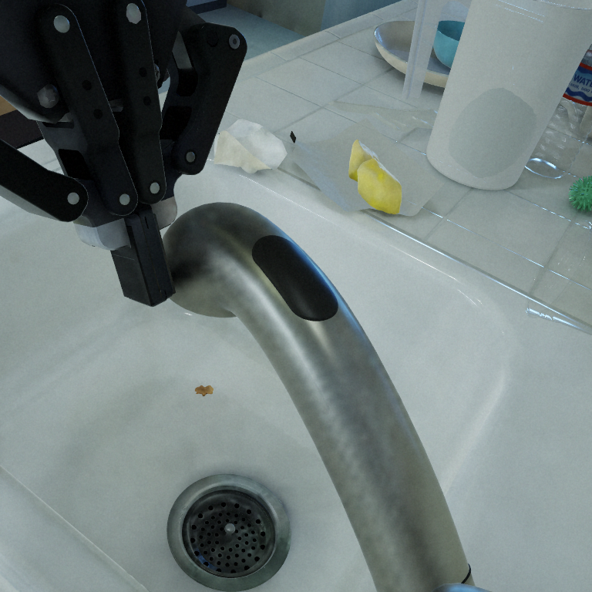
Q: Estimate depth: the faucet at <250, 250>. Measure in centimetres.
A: 21.9
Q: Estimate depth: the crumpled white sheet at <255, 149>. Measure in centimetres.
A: 64.9
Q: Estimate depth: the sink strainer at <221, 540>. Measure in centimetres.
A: 57.4
